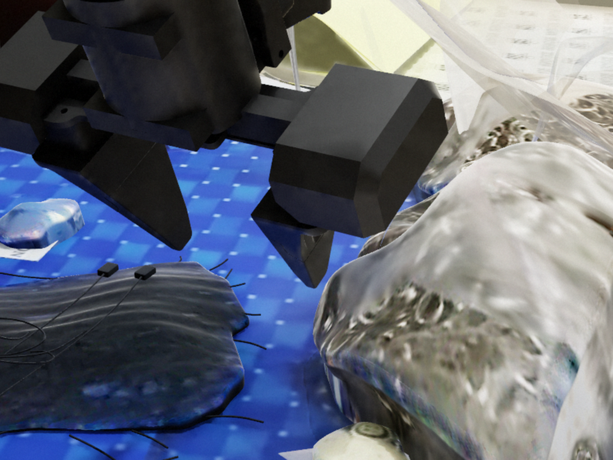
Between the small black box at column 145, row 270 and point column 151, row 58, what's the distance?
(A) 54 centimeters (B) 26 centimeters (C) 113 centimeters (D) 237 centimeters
B
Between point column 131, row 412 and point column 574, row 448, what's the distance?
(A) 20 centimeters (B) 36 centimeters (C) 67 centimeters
A
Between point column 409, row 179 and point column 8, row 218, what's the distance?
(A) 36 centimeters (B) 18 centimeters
A
